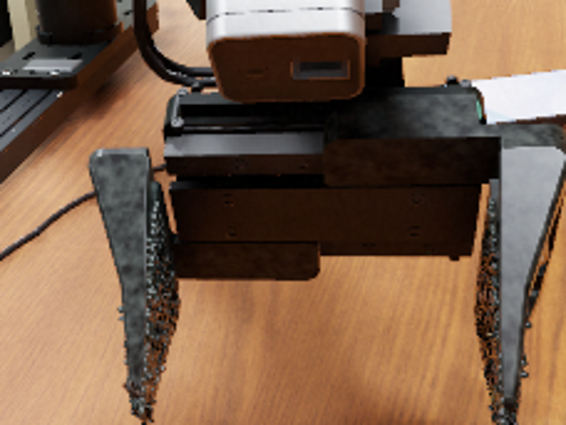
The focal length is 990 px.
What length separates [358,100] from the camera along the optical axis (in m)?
0.32

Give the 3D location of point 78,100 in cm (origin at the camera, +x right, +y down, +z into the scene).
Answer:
(-15.1, -8.3, 71.7)

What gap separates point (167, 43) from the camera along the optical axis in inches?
33.19

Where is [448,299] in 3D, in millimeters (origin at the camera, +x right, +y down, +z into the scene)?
(76, 41, 476)

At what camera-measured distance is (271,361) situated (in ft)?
1.43

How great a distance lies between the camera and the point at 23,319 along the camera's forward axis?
0.47 metres

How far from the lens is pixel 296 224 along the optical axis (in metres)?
0.33

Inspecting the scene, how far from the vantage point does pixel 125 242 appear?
0.966 ft

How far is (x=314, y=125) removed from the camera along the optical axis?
0.32 meters

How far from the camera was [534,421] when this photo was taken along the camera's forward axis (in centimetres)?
39.8

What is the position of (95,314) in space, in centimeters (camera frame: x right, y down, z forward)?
(-9.1, 5.0, 47.4)

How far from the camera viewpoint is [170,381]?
42.5 cm
